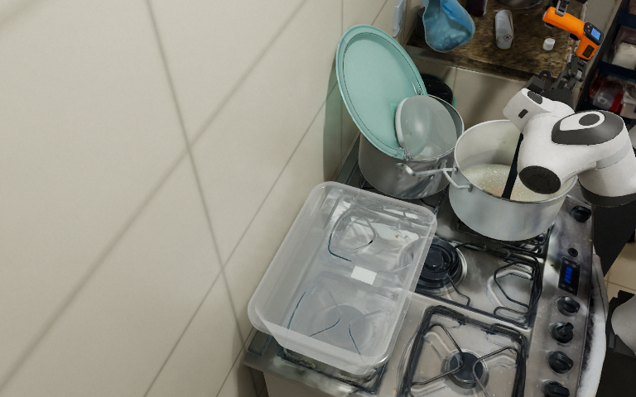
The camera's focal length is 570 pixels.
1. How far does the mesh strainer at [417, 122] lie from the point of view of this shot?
1.34 m
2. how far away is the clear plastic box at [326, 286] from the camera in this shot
1.29 m
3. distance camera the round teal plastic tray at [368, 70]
1.36 m
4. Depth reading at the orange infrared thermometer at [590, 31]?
1.30 m
